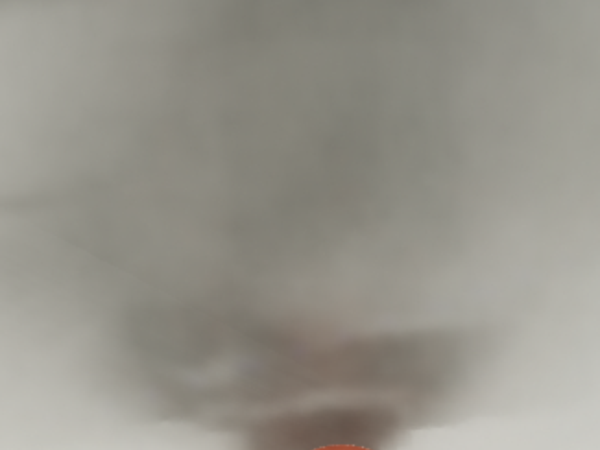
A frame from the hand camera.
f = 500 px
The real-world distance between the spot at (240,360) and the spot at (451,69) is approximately 10 centimeters.
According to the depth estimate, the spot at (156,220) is 11 centimeters from the camera.
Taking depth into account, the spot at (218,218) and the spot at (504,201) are 7 centimeters apart.
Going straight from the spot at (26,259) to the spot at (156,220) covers 4 centimeters.
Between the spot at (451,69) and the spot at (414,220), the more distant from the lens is the spot at (414,220).
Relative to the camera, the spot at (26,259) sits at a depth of 11 centimeters.
